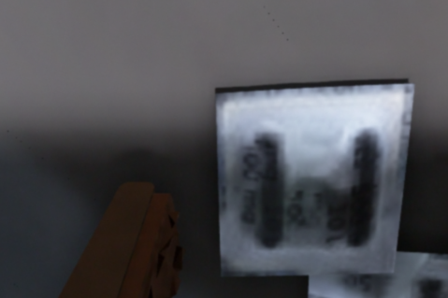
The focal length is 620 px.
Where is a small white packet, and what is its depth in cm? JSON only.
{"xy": [310, 184], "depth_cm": 8.4}
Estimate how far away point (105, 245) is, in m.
0.07
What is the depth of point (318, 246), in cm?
9.0
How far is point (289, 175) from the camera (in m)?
0.08
